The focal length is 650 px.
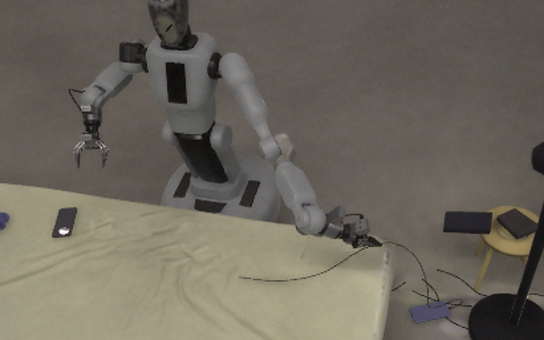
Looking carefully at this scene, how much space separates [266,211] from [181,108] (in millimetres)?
759

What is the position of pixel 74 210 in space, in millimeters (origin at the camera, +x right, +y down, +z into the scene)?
(-846, 174, 2781)

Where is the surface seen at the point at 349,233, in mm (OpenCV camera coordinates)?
(264, 215, 2199)

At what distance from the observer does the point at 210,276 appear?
247.6cm

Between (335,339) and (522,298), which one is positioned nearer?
(335,339)

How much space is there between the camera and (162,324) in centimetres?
232.8

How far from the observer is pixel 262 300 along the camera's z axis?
2375 mm

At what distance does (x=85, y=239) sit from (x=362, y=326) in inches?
46.73

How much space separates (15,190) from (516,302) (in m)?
2.211

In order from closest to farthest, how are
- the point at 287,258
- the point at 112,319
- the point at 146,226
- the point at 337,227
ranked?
1. the point at 337,227
2. the point at 112,319
3. the point at 287,258
4. the point at 146,226

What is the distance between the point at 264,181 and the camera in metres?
3.161

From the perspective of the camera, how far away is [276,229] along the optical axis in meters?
2.633

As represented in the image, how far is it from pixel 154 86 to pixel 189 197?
737 millimetres

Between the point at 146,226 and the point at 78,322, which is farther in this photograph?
the point at 146,226

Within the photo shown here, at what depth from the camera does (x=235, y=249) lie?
8.442 ft

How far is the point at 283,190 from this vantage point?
2231 mm

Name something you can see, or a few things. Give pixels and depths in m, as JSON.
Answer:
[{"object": "smartphone", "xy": [442, 311], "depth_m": 2.843}]

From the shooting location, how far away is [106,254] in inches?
102.25
